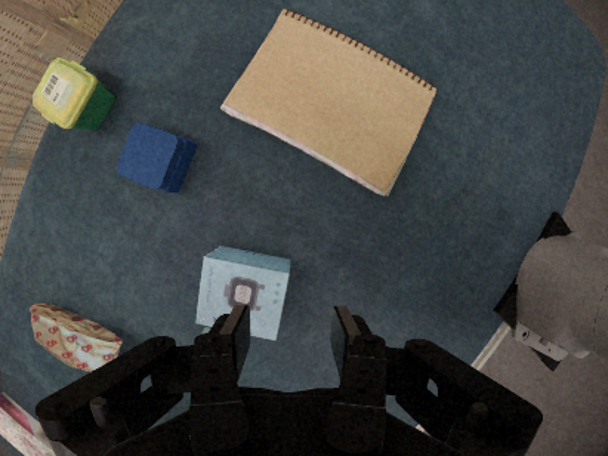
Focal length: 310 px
Along the tool axis, the tan notebook at (338, 98) sits beyond the tool tip by 20.2cm.
To grasp the blue block at (161, 166), the jaws have to slide left.
The fingertips will meet point (345, 125) after a gripper-frame move of 5.9cm right, 14.2cm up and 20.1cm forward.
To grasp the light blue box at (232, 287), the jaws have to slide left.
